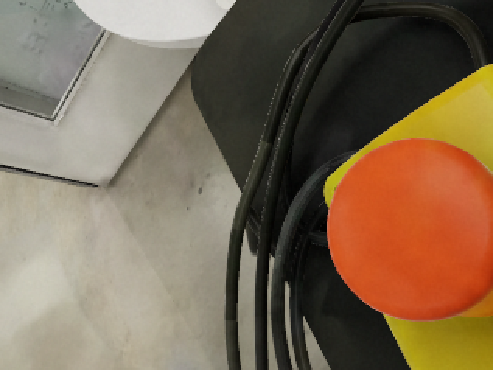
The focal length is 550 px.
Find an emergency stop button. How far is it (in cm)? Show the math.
Pixel: (490, 254)
Edges: (438, 139), (438, 319)
Apparent span = 319 - 139 = 180 px
Physical span ≈ 3.5 cm
Depth = focal length · physical span / apparent span = 550 · 3.5 / 180 = 10.7 cm
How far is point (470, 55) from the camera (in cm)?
20.5
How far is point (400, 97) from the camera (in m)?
0.222
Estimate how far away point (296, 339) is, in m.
0.229
